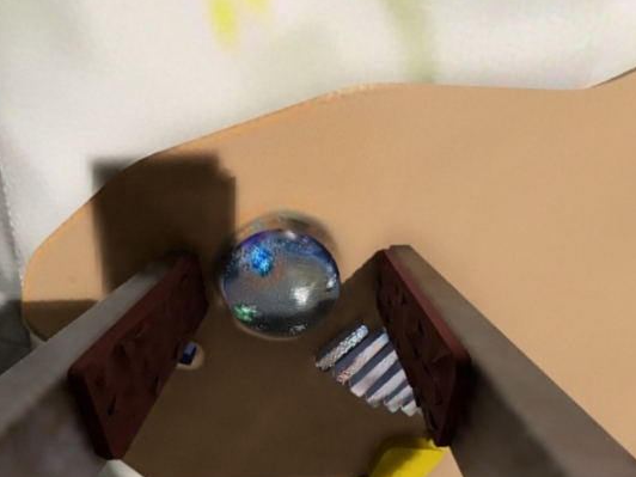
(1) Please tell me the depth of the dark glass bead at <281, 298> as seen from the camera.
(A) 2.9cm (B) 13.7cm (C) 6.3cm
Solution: C
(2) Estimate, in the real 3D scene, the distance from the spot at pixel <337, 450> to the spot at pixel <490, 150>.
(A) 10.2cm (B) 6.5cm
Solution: A
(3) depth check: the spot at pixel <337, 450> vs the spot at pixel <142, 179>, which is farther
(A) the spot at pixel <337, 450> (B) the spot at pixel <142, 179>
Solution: A
